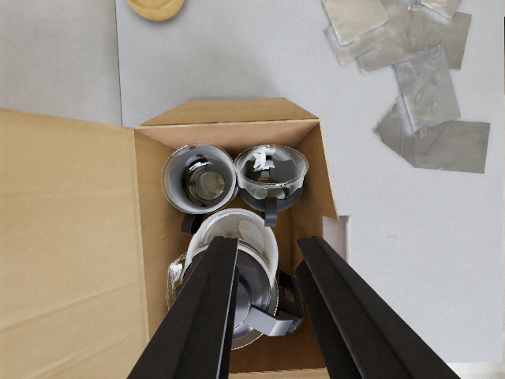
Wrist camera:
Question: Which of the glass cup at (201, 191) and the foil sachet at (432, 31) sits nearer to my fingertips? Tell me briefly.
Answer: The nearer one: the glass cup.

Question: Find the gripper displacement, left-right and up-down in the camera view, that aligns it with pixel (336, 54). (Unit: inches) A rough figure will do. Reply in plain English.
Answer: 5 in to the right and 8 in up, then it's aligned.

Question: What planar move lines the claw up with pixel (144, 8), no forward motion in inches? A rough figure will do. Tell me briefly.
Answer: Go 6 in to the left and 10 in up.

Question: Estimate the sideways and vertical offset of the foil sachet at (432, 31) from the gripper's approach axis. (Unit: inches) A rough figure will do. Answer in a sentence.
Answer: The gripper should go 11 in to the right and 9 in up.

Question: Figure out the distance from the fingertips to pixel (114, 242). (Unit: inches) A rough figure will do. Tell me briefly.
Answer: 5 in from the fingertips.

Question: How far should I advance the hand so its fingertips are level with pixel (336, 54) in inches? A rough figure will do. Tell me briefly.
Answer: Close to 9 in.

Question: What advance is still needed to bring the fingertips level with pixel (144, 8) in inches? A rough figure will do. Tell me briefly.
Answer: About 8 in.

